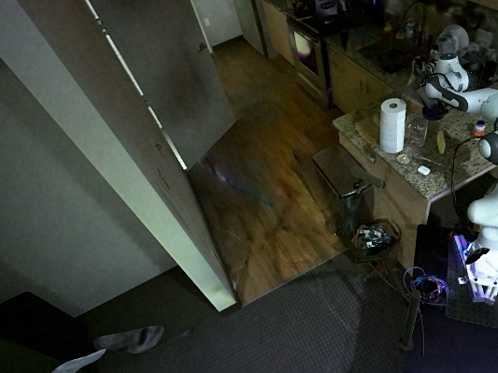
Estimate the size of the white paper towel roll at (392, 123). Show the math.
Actual size ≈ 30.7 cm
Opposite edges: (390, 153), (394, 98)
Size in the image = √((394 - 390)² + (153 - 98)²) = 55 px
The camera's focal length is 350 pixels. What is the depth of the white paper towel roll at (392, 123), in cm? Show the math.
Distance = focal length · actual size / size in the image = 350 · 30.7 / 55 = 195.4 cm
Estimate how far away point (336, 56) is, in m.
3.268
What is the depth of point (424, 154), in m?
1.927
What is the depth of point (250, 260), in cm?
280.5
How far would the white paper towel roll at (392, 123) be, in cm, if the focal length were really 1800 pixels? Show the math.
Distance = focal length · actual size / size in the image = 1800 · 30.7 / 55 = 1004.7 cm
